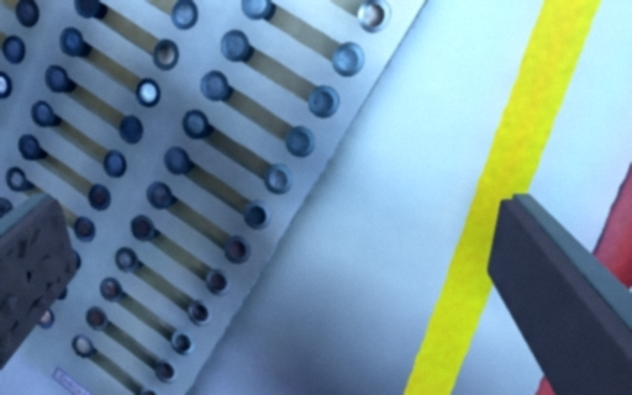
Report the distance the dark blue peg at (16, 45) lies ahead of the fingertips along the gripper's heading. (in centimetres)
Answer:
9.9
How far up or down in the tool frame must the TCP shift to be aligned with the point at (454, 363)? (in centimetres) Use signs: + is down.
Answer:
7.3
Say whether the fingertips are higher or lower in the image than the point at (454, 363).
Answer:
Higher
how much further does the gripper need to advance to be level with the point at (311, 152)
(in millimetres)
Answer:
61
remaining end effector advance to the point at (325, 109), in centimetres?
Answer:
6.4
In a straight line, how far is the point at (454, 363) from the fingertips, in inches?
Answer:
3.9
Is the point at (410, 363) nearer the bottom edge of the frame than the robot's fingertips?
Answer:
Yes
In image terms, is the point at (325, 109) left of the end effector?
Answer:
No
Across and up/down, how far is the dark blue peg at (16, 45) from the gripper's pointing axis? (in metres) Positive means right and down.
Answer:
(-0.109, -0.027)
